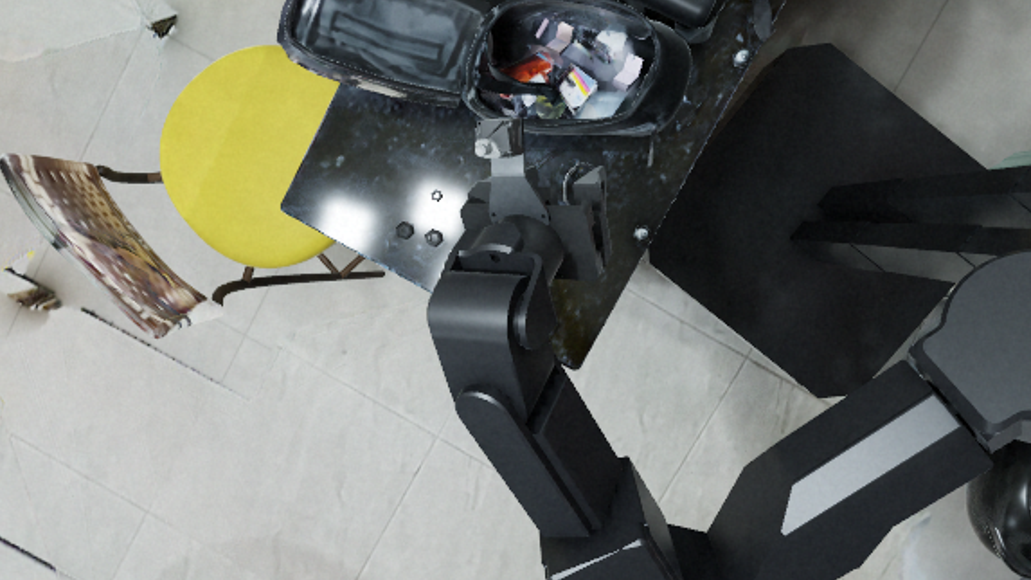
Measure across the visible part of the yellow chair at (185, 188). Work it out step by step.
Real size ≈ 33.0 cm
Endpoints: (166, 117), (221, 315)
Apparent size = √((221 − 166)² + (315 − 117)²) = 205 px
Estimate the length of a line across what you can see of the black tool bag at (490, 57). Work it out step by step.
Real size ≈ 40.5 cm
Endpoints: (277, 36), (689, 77)
Apparent size = √((689 − 277)² + (77 − 36)²) = 414 px
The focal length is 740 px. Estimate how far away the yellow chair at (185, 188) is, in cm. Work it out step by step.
Distance from the camera = focal length × real size ÷ apparent size = 740 × 33.0 ÷ 205 = 119.1 cm
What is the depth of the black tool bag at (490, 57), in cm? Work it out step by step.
Distance from the camera = focal length × real size ÷ apparent size = 740 × 40.5 ÷ 414 = 72.4 cm
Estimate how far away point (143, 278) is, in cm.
108.3
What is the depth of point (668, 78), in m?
0.733
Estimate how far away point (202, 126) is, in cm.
116.9
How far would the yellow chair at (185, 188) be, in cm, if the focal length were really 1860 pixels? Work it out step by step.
Distance from the camera = focal length × real size ÷ apparent size = 1860 × 33.0 ÷ 205 = 299.4 cm
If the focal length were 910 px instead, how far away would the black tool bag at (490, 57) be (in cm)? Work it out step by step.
Distance from the camera = focal length × real size ÷ apparent size = 910 × 40.5 ÷ 414 = 89.0 cm
